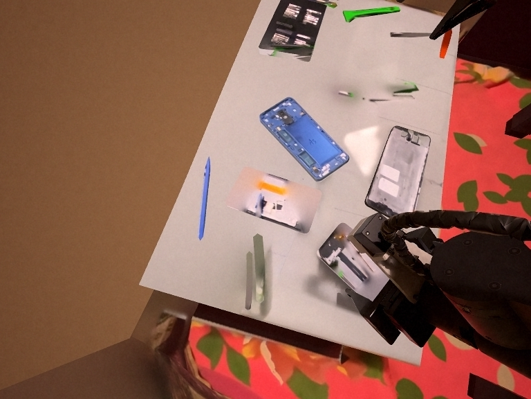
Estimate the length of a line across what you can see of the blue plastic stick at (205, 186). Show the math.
True size ~ 15.1 cm
Edge pixels: (200, 240), (208, 157)
Size in pixels = sqrt((208 - 200)**2 + (240 - 157)**2) = 83 px
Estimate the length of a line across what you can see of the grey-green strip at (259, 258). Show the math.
True size ~ 10.1 cm
Edge pixels: (258, 234), (261, 301)
Size in pixels = sqrt((261 - 258)**2 + (301 - 234)**2) = 67 px
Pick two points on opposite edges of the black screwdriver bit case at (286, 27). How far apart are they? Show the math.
True size ~ 11.1 cm
Edge pixels: (269, 22), (317, 37)
Size in pixels = sqrt((317 - 269)**2 + (37 - 22)**2) = 50 px
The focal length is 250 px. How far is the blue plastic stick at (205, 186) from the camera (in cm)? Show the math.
Depth = focal length * true size / size in pixels = 250 * 15.1 / 83 = 45.5 cm
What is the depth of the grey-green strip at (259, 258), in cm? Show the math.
Depth = focal length * true size / size in pixels = 250 * 10.1 / 67 = 37.7 cm
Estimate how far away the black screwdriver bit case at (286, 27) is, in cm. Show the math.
Depth = focal length * true size / size in pixels = 250 * 11.1 / 50 = 55.5 cm
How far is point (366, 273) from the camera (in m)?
0.387
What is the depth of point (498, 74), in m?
0.715
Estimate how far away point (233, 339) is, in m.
0.543
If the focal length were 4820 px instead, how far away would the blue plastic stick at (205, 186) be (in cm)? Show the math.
Depth = focal length * true size / size in pixels = 4820 * 15.1 / 83 = 876.9 cm
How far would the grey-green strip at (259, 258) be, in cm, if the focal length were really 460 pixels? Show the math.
Depth = focal length * true size / size in pixels = 460 * 10.1 / 67 = 69.3 cm
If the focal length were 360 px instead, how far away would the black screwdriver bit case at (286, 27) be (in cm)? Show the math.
Depth = focal length * true size / size in pixels = 360 * 11.1 / 50 = 79.9 cm
